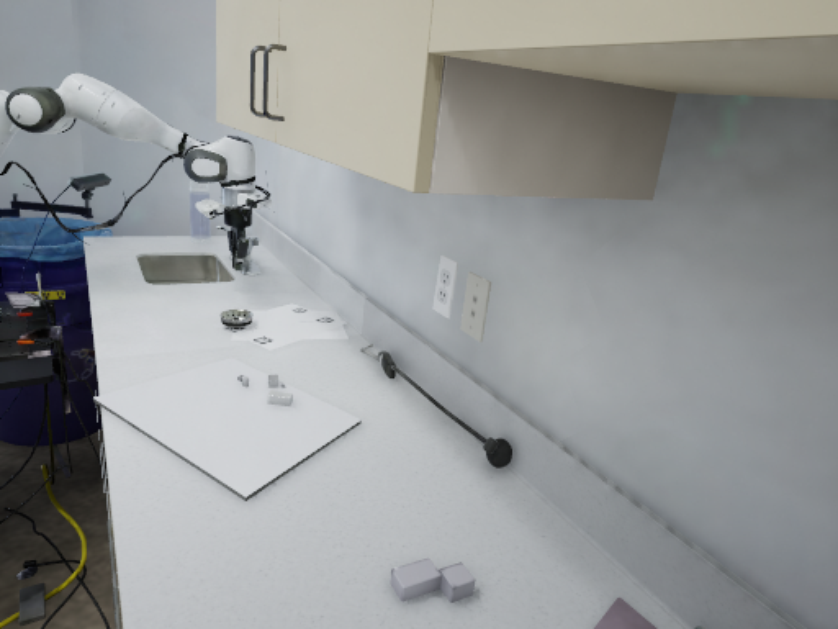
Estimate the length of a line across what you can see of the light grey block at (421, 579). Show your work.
Physical span: about 10.6 cm
Endpoints: (389, 578), (474, 581)
Apparent span = sqrt((474 - 389)^2 + (581 - 578)^2) = 85 px
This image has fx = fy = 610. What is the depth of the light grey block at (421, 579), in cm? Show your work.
Distance from the camera = focal length * physical span / apparent span = 610 * 10.6 / 85 = 76.1 cm
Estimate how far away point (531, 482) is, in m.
1.012
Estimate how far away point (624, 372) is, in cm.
83.6
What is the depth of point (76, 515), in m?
2.085
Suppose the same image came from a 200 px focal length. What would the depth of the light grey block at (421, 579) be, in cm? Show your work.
Distance from the camera = focal length * physical span / apparent span = 200 * 10.6 / 85 = 24.9 cm
